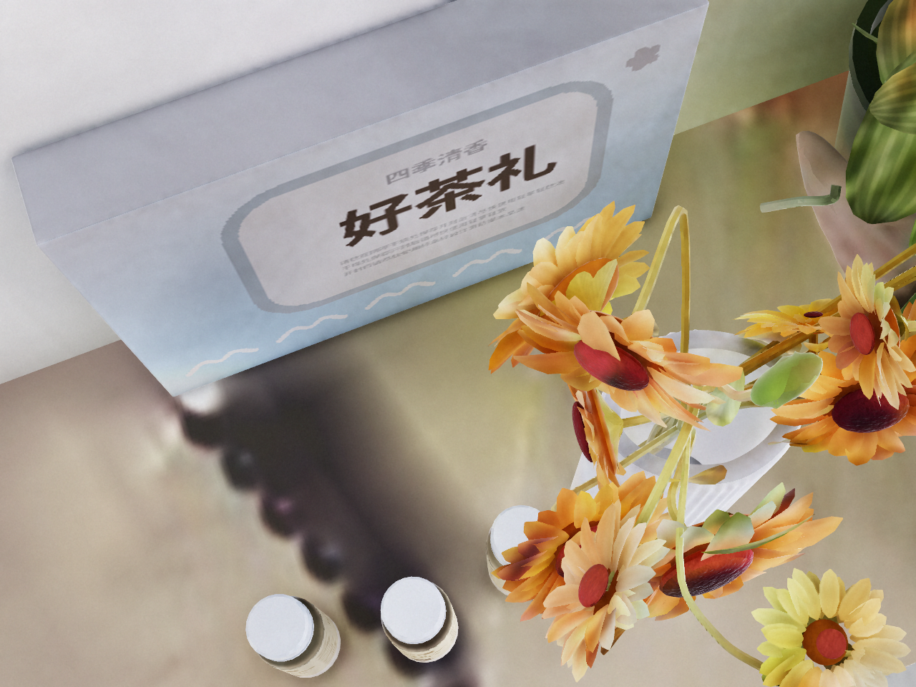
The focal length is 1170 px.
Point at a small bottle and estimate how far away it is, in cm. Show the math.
Location: (416, 612)
Edges: (386, 635), (450, 603)
Apparent span = sqrt((450 - 386)^2 + (635 - 603)^2) = 72 px
Actual span: about 3.8 cm
Distance = focal length * actual span / apparent span = 1170 * 3.8 / 72 = 61.8 cm
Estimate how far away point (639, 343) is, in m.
0.370
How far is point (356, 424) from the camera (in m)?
0.753
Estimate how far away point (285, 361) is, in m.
0.769
